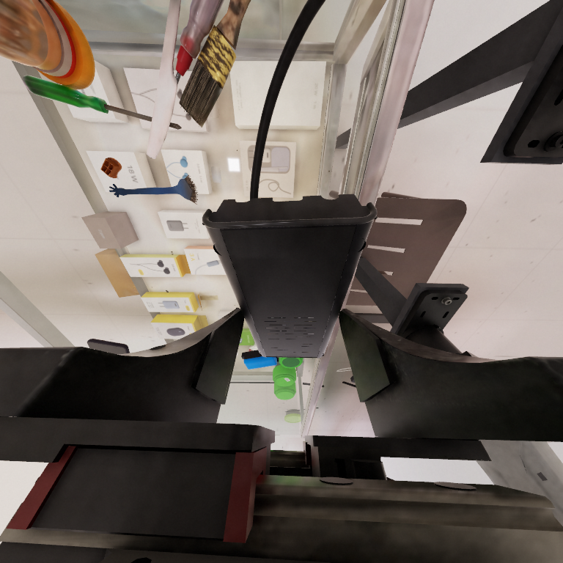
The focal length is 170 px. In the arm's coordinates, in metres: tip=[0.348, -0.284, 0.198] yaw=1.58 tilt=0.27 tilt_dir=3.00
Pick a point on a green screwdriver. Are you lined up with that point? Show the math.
Green screwdriver: at (69, 94)
Going straight down, the gripper lands at: (286, 257)
Gap right in the picture: about -0.200 m
Gap up in the picture: about 0.163 m
Picture right, in the arm's axes = (cos(yaw), sin(yaw)) = (cos(1.58), sin(1.58)) = (-0.009, 1.000)
Picture up, in the arm's axes = (-sin(yaw), cos(yaw)) = (-1.000, -0.009)
Move = gap right * picture right + gap up * picture up = -0.200 * (-0.009, 1.000) + 0.163 * (-1.000, -0.009) = (-0.161, -0.201) m
New position = tip + move = (0.348, -0.284) + (-0.161, -0.201) = (0.187, -0.485) m
Distance to move = sqrt((-0.161)^2 + (-0.201)^2) = 0.258 m
Lined up (within 0.02 m)? 0.258 >= 0.02, so no
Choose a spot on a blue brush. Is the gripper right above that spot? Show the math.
Blue brush: at (189, 188)
Going straight down, the gripper lands at: (286, 257)
Gap right in the picture: about -0.116 m
Gap up in the picture: about 0.083 m
Picture right, in the arm's axes = (cos(yaw), sin(yaw)) = (cos(1.58), sin(1.58)) = (-0.009, 1.000)
Picture up, in the arm's axes = (-sin(yaw), cos(yaw)) = (-1.000, -0.009)
Move = gap right * picture right + gap up * picture up = -0.116 * (-0.009, 1.000) + 0.083 * (-1.000, -0.009) = (-0.082, -0.117) m
New position = tip + move = (0.348, -0.284) + (-0.082, -0.117) = (0.266, -0.401) m
Distance to move = sqrt((-0.082)^2 + (-0.117)^2) = 0.143 m
Lined up (within 0.02 m)? 0.143 >= 0.02, so no
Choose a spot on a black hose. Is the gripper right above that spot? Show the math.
Black hose: at (287, 53)
Going straight down, the gripper lands at: (286, 257)
Gap right in the picture: about 0.003 m
Gap up in the picture: about 0.176 m
Picture right, in the arm's axes = (cos(yaw), sin(yaw)) = (cos(1.58), sin(1.58)) = (-0.009, 1.000)
Picture up, in the arm's axes = (-sin(yaw), cos(yaw)) = (-1.000, -0.009)
Move = gap right * picture right + gap up * picture up = 0.003 * (-0.009, 1.000) + 0.176 * (-1.000, -0.009) = (-0.176, 0.001) m
New position = tip + move = (0.348, -0.284) + (-0.176, 0.001) = (0.172, -0.283) m
Distance to move = sqrt((-0.176)^2 + 0.001^2) = 0.176 m
Lined up (within 0.02 m)? 0.176 >= 0.02, so no
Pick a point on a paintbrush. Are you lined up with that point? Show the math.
Paintbrush: at (195, 97)
Going straight down, the gripper lands at: (286, 257)
Gap right in the picture: about -0.085 m
Gap up in the picture: about 0.160 m
Picture right, in the arm's axes = (cos(yaw), sin(yaw)) = (cos(1.58), sin(1.58)) = (-0.009, 1.000)
Picture up, in the arm's axes = (-sin(yaw), cos(yaw)) = (-1.000, -0.009)
Move = gap right * picture right + gap up * picture up = -0.085 * (-0.009, 1.000) + 0.160 * (-1.000, -0.009) = (-0.159, -0.086) m
New position = tip + move = (0.348, -0.284) + (-0.159, -0.086) = (0.189, -0.370) m
Distance to move = sqrt((-0.159)^2 + (-0.086)^2) = 0.181 m
Lined up (within 0.02 m)? 0.181 >= 0.02, so no
